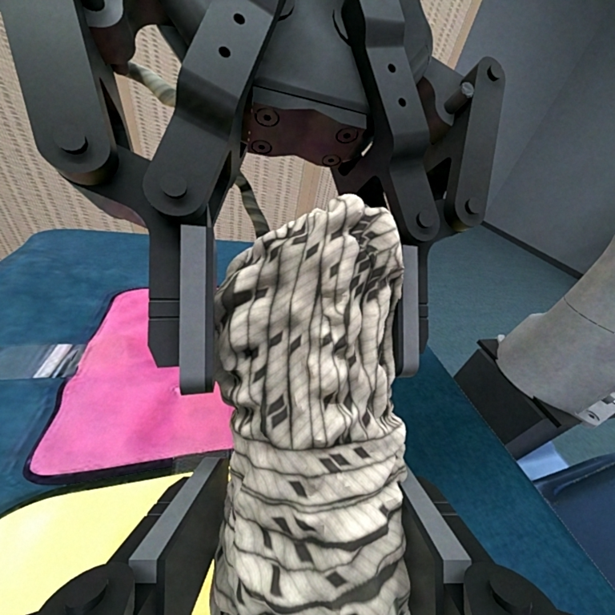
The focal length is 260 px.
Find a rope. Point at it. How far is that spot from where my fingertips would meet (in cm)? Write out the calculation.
Where the fingertips would meet: pixel (302, 496), depth: about 7.9 cm
Rope: pixel (312, 461), depth: about 5.8 cm
Forward = object depth - fingertip depth = 5.8 - 7.9 = -2.1 cm
Right of the fingertips: about 0.3 cm
Down from the fingertips: about -2.3 cm
Straight-line distance = sqrt(forward^2 + right^2 + down^2) = sqrt((-2.1)^2 + 0.3^2 + (-2.3)^2) = 3.1 cm
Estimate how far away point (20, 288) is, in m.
0.39
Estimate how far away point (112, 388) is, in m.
0.29
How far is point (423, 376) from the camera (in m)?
0.41
